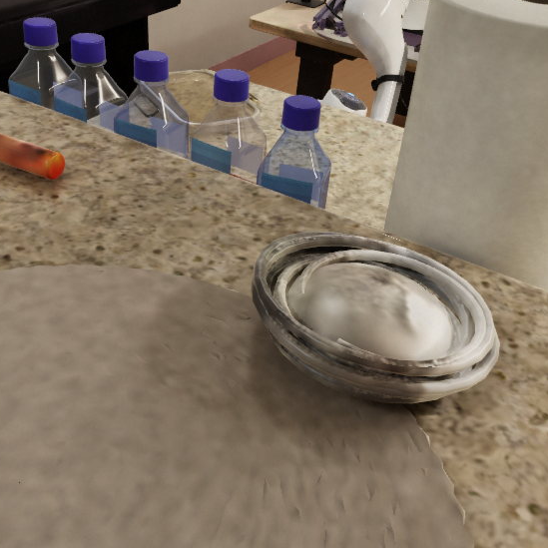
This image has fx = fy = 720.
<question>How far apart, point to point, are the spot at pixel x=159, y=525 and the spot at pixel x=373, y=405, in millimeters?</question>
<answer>131</answer>
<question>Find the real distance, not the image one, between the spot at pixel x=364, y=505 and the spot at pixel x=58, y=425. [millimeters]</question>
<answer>153</answer>
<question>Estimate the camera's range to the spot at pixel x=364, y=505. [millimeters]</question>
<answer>332</answer>
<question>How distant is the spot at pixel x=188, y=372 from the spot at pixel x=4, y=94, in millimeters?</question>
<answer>428</answer>
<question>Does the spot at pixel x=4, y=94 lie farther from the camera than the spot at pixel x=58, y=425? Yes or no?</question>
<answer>yes</answer>
